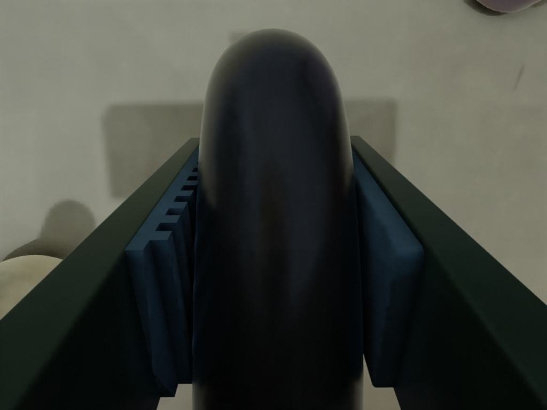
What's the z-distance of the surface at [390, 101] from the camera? Looks like 20.4 centimetres.
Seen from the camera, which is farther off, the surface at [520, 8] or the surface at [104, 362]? The surface at [520, 8].
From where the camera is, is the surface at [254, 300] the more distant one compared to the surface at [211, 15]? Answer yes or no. No
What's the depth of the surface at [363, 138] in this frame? The depth is 20.6 centimetres.
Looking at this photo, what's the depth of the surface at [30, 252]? It's about 20.2 centimetres away.
